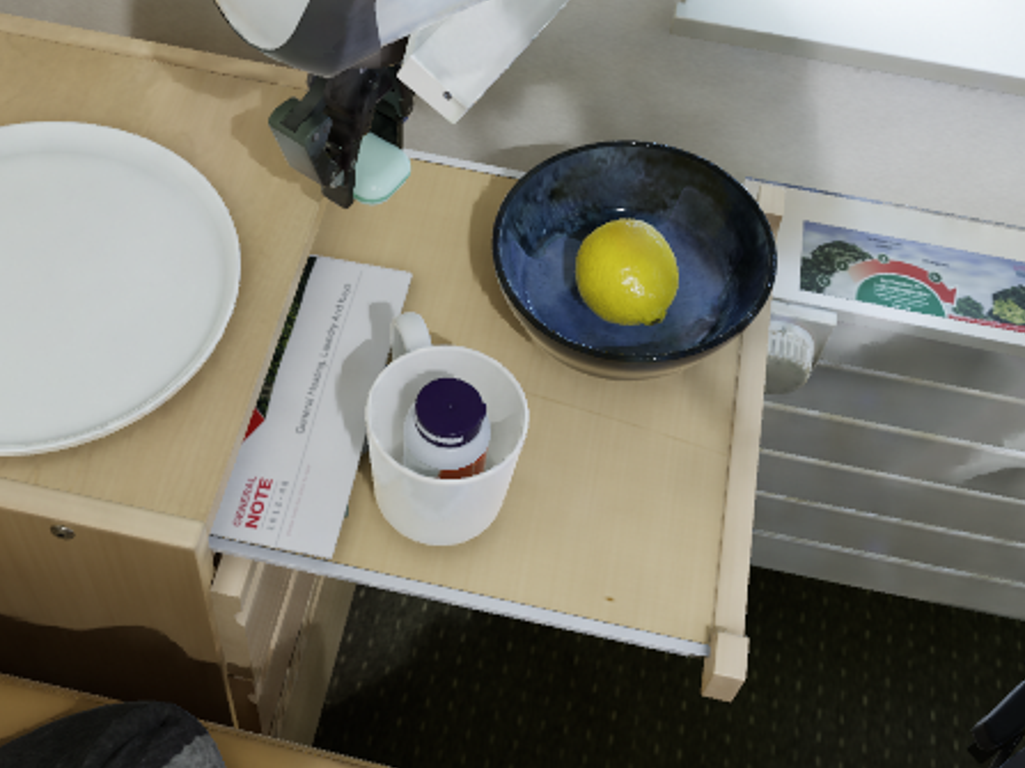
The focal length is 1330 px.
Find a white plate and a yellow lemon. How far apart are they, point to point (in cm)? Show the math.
White plate: at (92, 237), depth ~ 87.7 cm
Yellow lemon: at (615, 292), depth ~ 86.5 cm
Gap across the image ~ 34.5 cm
Depth gap = 87.7 - 86.5 = 1.2 cm
Distance = sqrt(gap across the image**2 + depth gap**2) = sqrt(34.5**2 + 1.2**2) = 34.5 cm
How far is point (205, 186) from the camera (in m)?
0.892
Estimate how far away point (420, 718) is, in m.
1.452
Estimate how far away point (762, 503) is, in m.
1.289
